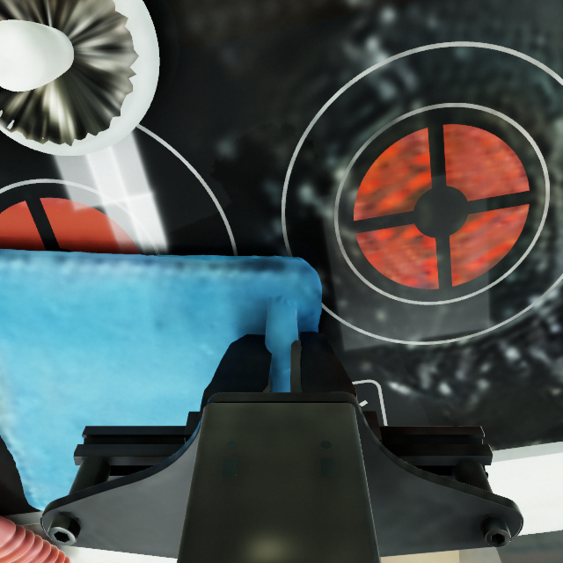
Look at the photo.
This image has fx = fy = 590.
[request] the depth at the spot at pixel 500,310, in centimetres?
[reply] ~18.4 centimetres.
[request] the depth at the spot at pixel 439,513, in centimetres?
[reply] ~12.3 centimetres.
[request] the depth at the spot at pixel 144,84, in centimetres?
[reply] ~13.2 centimetres.
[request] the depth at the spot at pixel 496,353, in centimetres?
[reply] ~19.2 centimetres.
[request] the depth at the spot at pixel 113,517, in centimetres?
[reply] ~12.4 centimetres.
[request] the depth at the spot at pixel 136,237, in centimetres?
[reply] ~17.2 centimetres.
